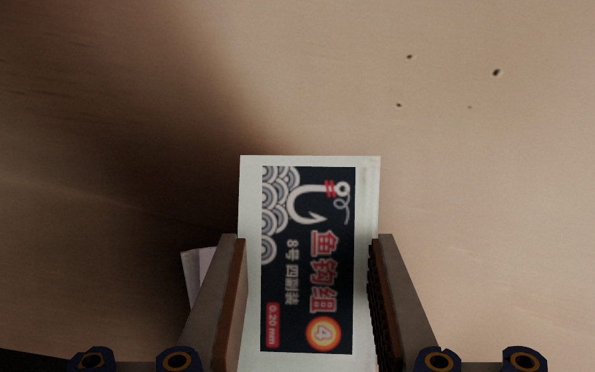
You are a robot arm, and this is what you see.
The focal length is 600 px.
Input: What depth would a depth sensor at the camera report for point (307, 182)?
Output: The depth of point (307, 182) is 7.6 in.
Input: Looking at this photo, what's the depth of point (363, 168)?
Output: Point (363, 168) lies at roughly 7.5 in from the camera.
Input: So how far away from us is point (365, 178) in this picture?
Output: The z-distance from the camera to point (365, 178) is 7.5 in.
Input: In terms of distance to the camera, which is greater: point (357, 284) or point (222, 344)?
Output: Of the pair point (357, 284) and point (222, 344), the one farther out is point (357, 284).
